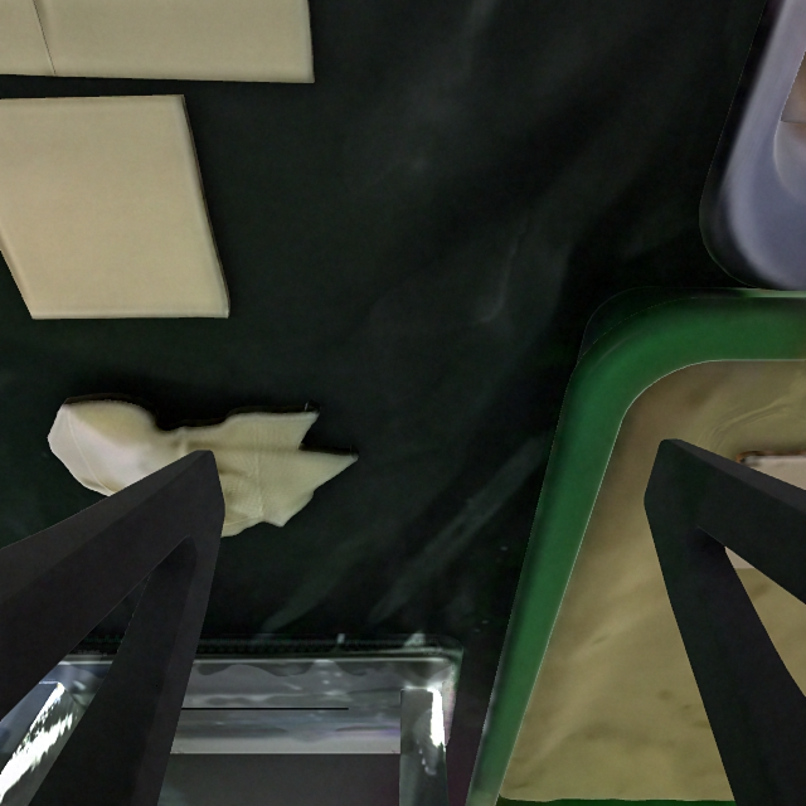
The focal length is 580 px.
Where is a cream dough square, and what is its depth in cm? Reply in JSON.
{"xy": [108, 171], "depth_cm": 12.8}
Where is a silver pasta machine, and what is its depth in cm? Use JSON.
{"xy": [335, 670], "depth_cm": 24.7}
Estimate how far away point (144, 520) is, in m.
0.072
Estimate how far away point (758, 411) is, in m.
0.136
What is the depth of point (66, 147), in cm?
12.5
